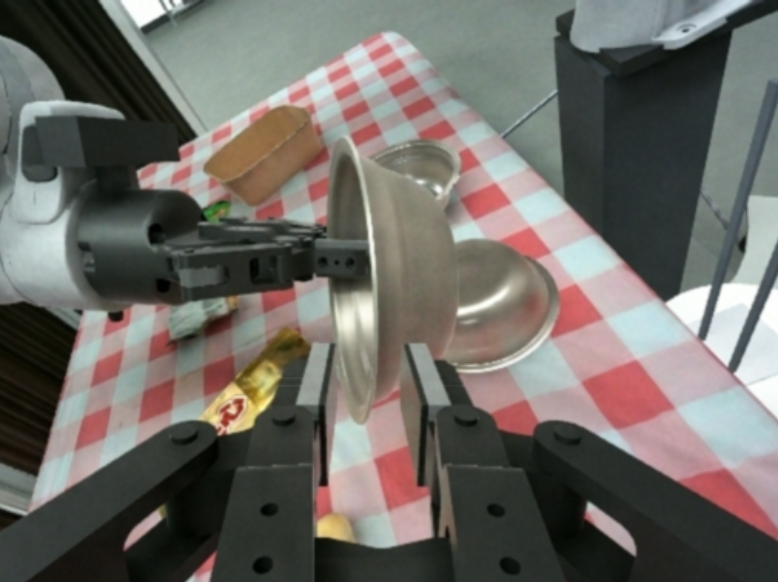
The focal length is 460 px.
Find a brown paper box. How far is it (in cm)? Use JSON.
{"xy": [288, 143], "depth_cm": 62.4}
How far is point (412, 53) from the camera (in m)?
0.760
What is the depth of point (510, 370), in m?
0.350
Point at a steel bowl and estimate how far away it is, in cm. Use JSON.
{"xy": [425, 270], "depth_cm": 17.5}
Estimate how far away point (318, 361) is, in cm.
12.1
